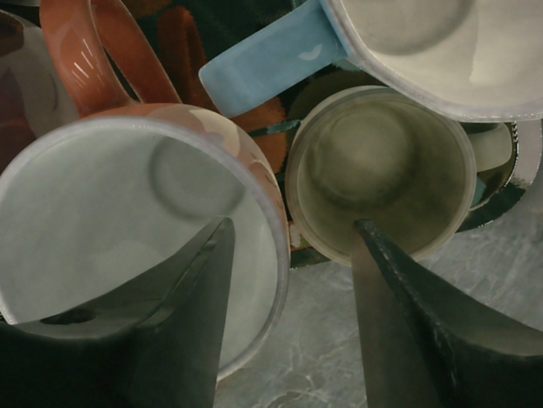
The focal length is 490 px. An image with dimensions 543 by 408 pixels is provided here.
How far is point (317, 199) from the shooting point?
0.216m

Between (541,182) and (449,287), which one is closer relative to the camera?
(449,287)

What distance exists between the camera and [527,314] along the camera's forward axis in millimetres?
250

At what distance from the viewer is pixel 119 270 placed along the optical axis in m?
0.188

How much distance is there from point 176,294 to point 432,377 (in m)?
0.045

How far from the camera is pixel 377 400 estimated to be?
0.363 ft

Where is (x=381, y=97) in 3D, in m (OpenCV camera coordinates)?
(0.037, -0.036, 0.165)

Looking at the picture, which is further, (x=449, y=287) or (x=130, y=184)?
(x=130, y=184)

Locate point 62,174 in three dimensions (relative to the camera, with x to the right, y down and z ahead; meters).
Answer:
(-0.067, -0.009, 0.159)

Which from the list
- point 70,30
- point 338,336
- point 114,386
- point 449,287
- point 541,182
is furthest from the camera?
point 338,336

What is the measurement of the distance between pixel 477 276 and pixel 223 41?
16.6 centimetres

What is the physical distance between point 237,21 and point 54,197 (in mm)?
105

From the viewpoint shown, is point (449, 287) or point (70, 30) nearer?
point (449, 287)

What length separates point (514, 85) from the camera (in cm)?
12.3

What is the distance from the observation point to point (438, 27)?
0.200 m

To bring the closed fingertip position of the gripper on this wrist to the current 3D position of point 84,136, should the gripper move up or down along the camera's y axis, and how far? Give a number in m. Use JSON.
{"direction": "up", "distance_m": 0.021}

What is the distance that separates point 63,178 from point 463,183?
13.6 centimetres

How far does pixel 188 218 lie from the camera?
230mm

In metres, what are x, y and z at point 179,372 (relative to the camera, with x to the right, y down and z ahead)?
(-0.016, 0.030, 0.087)

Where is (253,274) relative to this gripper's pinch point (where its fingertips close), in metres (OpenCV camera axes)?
(-0.013, 0.024, 0.034)

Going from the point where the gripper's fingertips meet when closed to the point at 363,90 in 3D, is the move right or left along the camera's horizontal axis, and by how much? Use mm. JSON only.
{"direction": "right", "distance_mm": 25}

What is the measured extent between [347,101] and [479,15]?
6.7 cm

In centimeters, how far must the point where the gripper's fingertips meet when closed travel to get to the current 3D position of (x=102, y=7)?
8.7

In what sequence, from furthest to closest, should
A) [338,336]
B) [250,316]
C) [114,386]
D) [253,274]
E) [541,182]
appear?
[338,336] → [541,182] → [253,274] → [250,316] → [114,386]

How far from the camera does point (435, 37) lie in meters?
0.200

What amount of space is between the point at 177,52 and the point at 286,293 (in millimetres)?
129

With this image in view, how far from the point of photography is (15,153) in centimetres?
15.4
